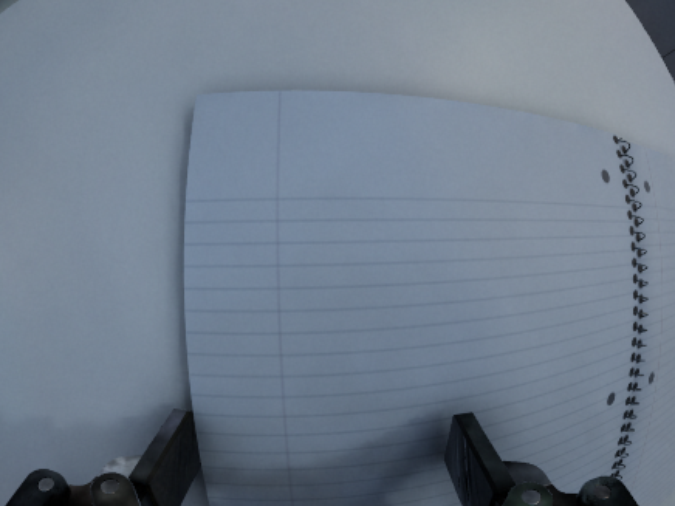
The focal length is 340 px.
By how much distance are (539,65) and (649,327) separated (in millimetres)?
153

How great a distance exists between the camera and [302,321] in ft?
0.342

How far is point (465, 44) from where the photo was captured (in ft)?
0.421

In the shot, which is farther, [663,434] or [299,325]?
[663,434]

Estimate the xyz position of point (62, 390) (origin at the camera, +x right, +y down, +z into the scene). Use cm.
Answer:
(-11.1, 5.7, 9.7)

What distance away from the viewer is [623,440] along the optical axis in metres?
0.120

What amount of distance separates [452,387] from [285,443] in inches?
2.37

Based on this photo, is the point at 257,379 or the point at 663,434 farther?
the point at 663,434

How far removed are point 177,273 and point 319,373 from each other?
5.9 centimetres

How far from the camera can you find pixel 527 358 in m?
0.112

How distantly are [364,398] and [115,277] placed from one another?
0.097 m

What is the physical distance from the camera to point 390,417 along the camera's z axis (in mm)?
105

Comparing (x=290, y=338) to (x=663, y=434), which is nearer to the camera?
(x=290, y=338)

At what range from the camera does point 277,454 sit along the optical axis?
0.327 feet

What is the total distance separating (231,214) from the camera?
10.4cm

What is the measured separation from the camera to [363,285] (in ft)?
0.352

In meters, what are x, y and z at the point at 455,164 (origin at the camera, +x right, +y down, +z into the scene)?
(0.043, -0.032, 0.114)

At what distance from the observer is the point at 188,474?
8.6cm

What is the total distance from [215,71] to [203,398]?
0.120m

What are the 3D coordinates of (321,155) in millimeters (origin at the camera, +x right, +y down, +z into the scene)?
(-5, -32, 109)

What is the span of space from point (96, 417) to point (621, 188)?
0.844 feet
